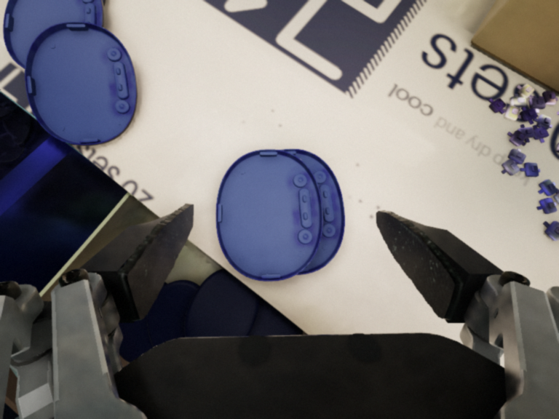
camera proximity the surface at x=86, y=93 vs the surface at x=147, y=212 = surface at x=86, y=93
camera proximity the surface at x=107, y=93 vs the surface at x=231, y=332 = surface at x=107, y=93
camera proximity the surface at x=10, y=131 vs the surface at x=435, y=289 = surface at x=435, y=289
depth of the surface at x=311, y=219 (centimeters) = 14.6
